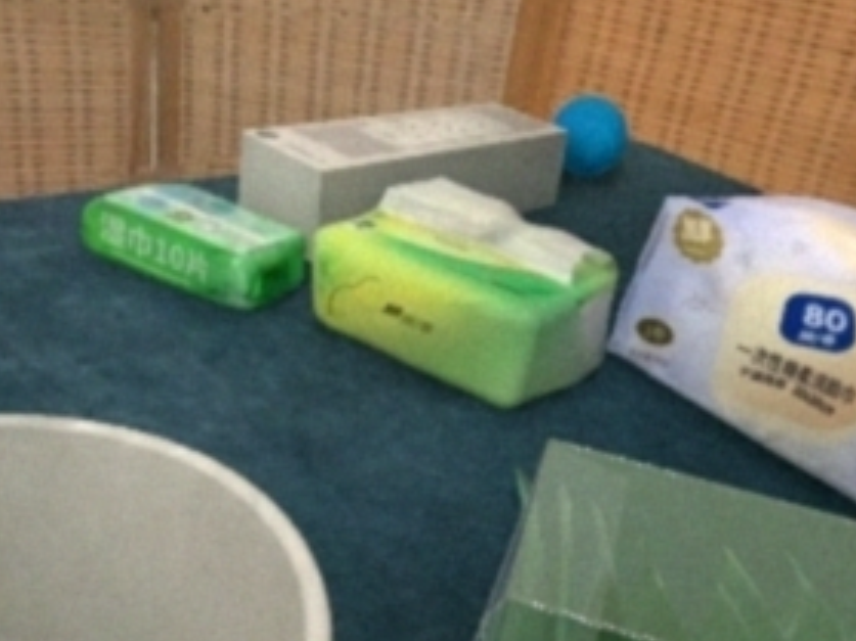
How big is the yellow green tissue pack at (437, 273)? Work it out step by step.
Actual span ≈ 16.0 cm
Edge pixels: (332, 223), (604, 354)
Span in the image = √((604 − 332)² + (354 − 223)²) = 302 px
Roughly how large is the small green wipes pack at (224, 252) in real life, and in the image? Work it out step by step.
Actual span ≈ 12.6 cm
Edge pixels: (92, 199), (300, 283)
Span in the image = √((300 − 92)² + (283 − 199)²) = 224 px
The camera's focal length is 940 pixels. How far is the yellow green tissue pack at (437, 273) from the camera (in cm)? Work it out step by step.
Distance from the camera = focal length × actual span ÷ span in the image = 940 × 16.0 ÷ 302 = 49.8 cm
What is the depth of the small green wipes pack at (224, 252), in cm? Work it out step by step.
Distance from the camera = focal length × actual span ÷ span in the image = 940 × 12.6 ÷ 224 = 52.9 cm
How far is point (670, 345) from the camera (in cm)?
50.0
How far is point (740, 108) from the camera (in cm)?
118.5
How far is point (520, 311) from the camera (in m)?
0.444
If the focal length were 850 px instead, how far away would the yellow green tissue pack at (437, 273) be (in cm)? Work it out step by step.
Distance from the camera = focal length × actual span ÷ span in the image = 850 × 16.0 ÷ 302 = 45.0 cm
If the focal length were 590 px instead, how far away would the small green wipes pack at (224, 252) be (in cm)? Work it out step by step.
Distance from the camera = focal length × actual span ÷ span in the image = 590 × 12.6 ÷ 224 = 33.2 cm
